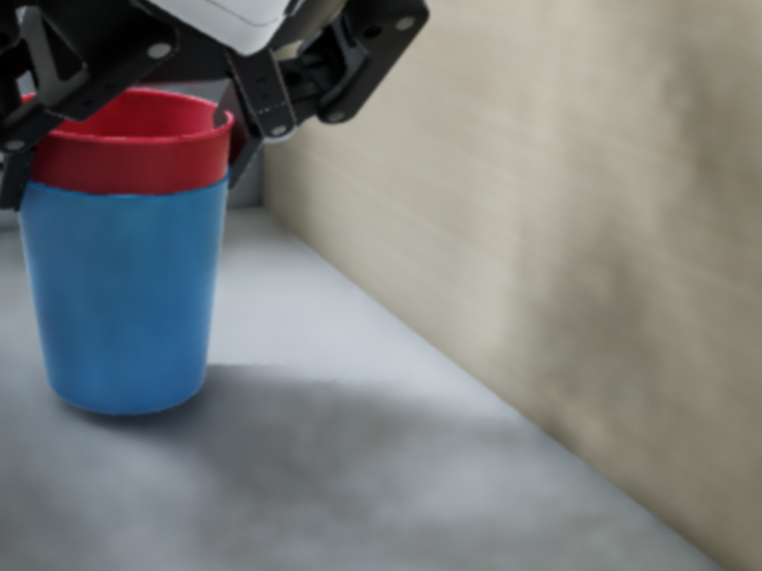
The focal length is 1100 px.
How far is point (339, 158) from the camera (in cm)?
49.6
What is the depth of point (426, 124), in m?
0.43
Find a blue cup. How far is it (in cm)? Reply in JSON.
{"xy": [148, 289], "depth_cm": 35.4}
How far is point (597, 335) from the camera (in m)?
0.36
